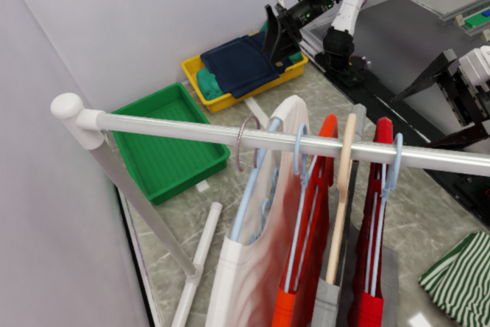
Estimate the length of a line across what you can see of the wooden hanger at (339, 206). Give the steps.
True size ≈ 16.0 cm
Endpoints: (329, 283), (353, 113)
Size in the image = √((353 - 329)² + (283 - 113)²) = 172 px
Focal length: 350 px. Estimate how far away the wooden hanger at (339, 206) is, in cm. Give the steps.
Distance = focal length · true size / size in the image = 350 · 16.0 / 172 = 32.6 cm
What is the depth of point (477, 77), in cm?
44.2
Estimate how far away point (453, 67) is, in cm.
113.5
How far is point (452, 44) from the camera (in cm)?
121.2
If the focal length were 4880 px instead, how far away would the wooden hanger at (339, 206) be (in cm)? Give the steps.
Distance = focal length · true size / size in the image = 4880 · 16.0 / 172 = 454.0 cm
